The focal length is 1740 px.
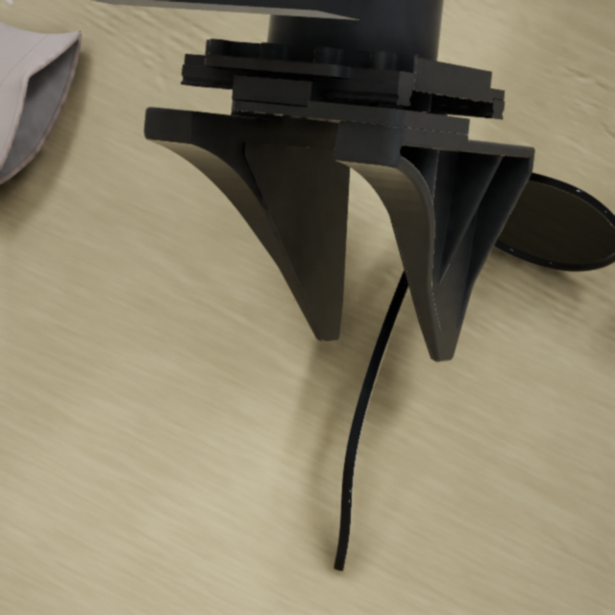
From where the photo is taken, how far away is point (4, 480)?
0.638 metres

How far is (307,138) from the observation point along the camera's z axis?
0.616m

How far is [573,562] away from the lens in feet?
2.040

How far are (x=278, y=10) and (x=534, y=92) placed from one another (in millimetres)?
235

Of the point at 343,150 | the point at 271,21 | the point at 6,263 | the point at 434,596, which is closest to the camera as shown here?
the point at 343,150

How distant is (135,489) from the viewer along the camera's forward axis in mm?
635

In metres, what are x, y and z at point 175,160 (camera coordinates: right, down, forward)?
(-0.052, -0.058, 0.691)

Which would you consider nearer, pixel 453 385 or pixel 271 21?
pixel 271 21

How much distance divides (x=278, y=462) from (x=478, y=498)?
7.4 cm

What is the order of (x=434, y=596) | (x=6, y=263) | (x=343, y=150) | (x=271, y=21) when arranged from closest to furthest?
(x=343, y=150) → (x=271, y=21) → (x=434, y=596) → (x=6, y=263)

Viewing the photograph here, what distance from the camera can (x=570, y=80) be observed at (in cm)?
70.4

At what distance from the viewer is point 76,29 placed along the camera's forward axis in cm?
71.7

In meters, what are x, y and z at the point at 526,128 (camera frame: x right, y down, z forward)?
(0.087, -0.071, 0.695)

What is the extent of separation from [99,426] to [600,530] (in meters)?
0.187

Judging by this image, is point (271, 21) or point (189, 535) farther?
point (189, 535)

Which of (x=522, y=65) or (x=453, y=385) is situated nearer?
(x=453, y=385)

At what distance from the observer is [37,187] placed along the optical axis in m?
0.687

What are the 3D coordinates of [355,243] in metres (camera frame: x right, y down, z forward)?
(0.018, -0.025, 0.675)

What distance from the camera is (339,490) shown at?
0.634m

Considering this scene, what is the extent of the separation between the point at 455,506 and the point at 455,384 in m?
0.047

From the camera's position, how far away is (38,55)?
689mm

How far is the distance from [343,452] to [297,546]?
0.039 metres

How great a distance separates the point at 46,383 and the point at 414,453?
140 millimetres
